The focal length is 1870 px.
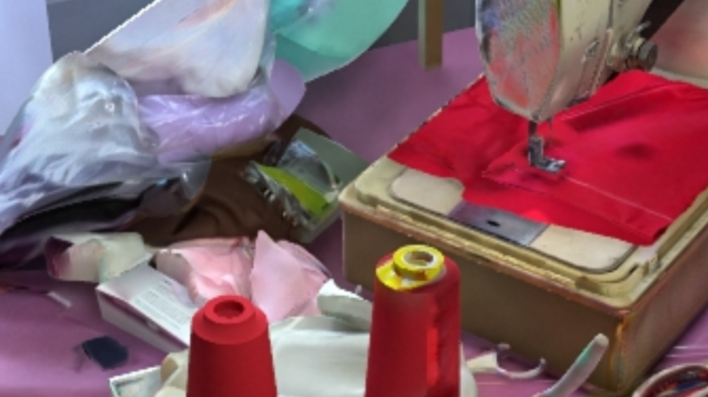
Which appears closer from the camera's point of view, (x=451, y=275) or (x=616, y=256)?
(x=451, y=275)

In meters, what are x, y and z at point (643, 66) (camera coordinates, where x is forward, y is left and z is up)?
(1.279, -0.194, 0.089)

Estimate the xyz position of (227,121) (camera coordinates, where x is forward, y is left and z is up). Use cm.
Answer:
(141.5, 9.6, 5.8)

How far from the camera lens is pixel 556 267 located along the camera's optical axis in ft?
4.170

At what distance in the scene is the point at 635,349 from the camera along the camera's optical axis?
128.7 cm

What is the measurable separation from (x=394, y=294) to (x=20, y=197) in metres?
0.452

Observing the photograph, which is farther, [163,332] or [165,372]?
[163,332]

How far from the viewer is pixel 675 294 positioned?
4.325 feet

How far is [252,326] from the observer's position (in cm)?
95.2

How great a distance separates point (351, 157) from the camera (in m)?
1.472

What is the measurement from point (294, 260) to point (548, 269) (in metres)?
0.193

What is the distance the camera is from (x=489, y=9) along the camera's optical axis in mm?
1247

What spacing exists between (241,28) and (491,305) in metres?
0.289

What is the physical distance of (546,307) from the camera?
50.73 inches

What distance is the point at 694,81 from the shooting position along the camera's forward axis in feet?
4.783

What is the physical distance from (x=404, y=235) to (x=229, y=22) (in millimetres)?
214

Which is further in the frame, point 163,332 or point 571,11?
point 163,332
